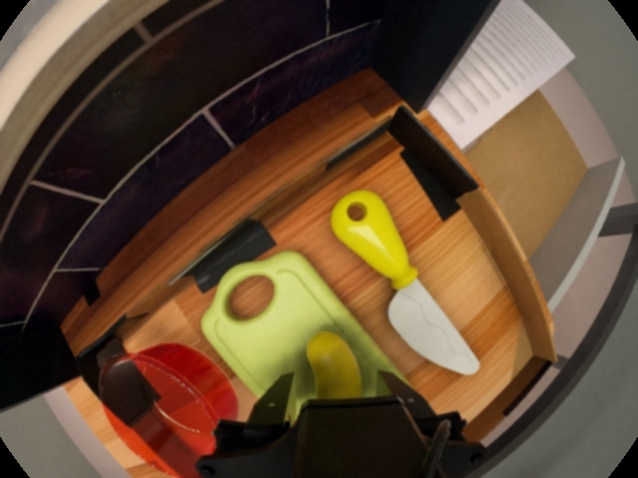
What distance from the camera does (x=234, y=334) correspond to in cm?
13.5

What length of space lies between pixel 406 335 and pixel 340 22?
6.84 inches

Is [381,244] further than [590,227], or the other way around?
[590,227]

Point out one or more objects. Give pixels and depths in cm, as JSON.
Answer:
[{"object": "yellow banana", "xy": [327, 356], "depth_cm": 11.2}, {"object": "low brown wall", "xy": [265, 209], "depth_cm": 13.8}, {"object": "knife", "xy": [375, 234], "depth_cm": 13.2}]

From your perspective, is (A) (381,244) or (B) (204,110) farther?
(A) (381,244)

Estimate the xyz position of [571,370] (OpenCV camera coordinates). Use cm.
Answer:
(29.7, 15.5, 17.0)

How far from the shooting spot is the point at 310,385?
0.434 ft

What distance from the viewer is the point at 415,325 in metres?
0.136

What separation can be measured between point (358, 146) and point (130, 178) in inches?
5.02

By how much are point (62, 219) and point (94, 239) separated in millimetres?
36

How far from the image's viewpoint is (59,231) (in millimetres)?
84

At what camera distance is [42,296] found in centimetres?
10.0

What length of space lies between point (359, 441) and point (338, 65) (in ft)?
0.581

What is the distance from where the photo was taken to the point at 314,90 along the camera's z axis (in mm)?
148

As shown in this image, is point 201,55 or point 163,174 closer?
point 201,55

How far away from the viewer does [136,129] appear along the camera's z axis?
0.271 feet

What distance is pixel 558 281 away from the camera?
0.566 feet

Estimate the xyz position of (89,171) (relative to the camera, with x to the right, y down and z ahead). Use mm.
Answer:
(-99, -29, 78)
